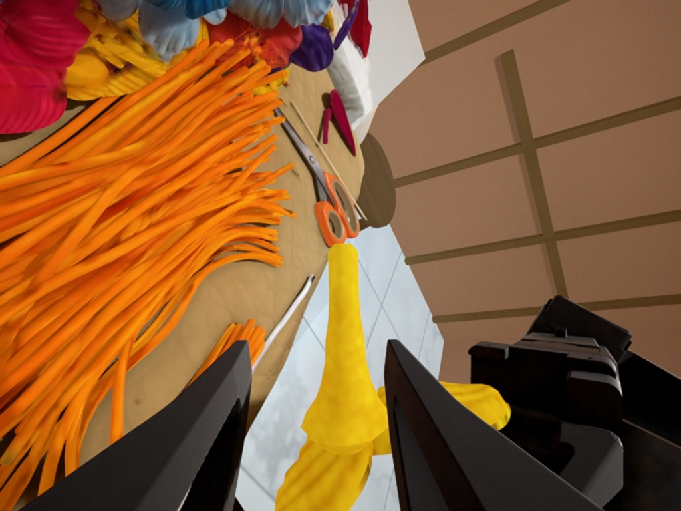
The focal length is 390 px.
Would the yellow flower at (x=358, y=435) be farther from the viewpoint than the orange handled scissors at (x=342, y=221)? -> No
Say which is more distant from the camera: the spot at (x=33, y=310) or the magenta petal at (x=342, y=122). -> magenta petal at (x=342, y=122)
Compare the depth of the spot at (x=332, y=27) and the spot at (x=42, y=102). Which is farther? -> spot at (x=332, y=27)
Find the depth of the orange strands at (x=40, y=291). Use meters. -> 0.182
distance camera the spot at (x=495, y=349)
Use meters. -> 0.198
